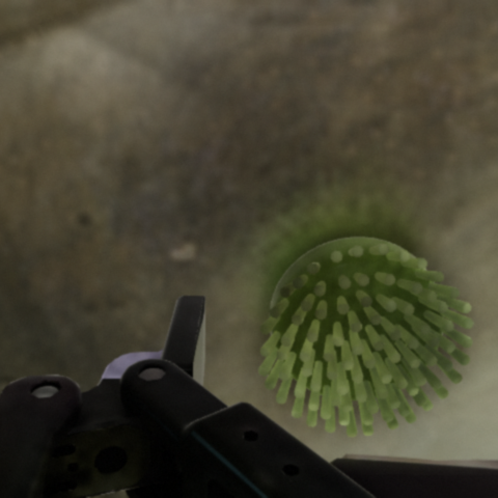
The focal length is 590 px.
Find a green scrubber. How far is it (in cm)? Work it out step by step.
Location: (343, 324)
Endpoints: (271, 302), (462, 379)
Apparent size = √((462 - 271)² + (379 - 302)²) = 206 px
True size ≈ 6.1 cm
Distance = focal length × true size / apparent size = 590 × 6.1 / 206 = 17.5 cm
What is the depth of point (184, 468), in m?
0.09
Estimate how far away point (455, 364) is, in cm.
20.6
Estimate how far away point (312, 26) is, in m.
0.16
